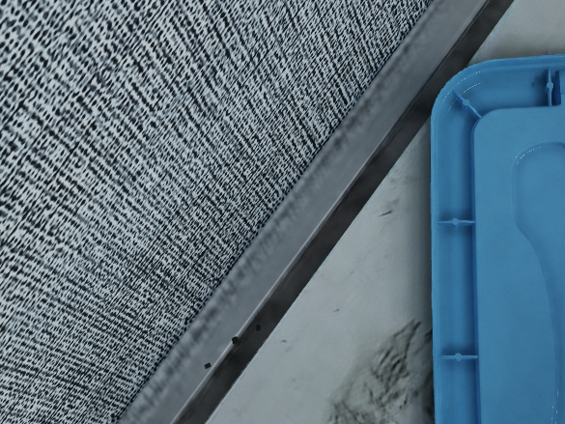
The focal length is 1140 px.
1. How far away from the viewer does the spot at column 81, row 72 sit (cm)? Roughly is fine. Leave out the unit.
42
2. Camera distance of the spot at column 474, row 390 (cm)? Roughly is fine. Leave out the unit.
63
3. distance from camera to the spot at column 523, row 306 (cm)? Roughly is fine. Leave out the unit.
63
4. depth from camera for the spot at column 39, row 193
Measure in cm. Roughly is fine. Leave out the unit.
45
5. From where the camera stands, is the spot at column 59, row 126 or the spot at column 562, row 367 closer?
spot at column 59, row 126
6. Give the 3D distance separating the spot at column 562, row 367 and the spot at column 59, row 126. Measure in cm. Roughly is fine. Leave out the unit.
32
7. Please report the distance between the lens and the spot at column 402, row 36. Measure in cm. Roughly is fine. Leave out the unit.
70
8. Tell me how far it is between the spot at column 523, row 306 and the spot at column 402, row 36. Measure in cm. Roughly is fine. Leave out the unit.
18
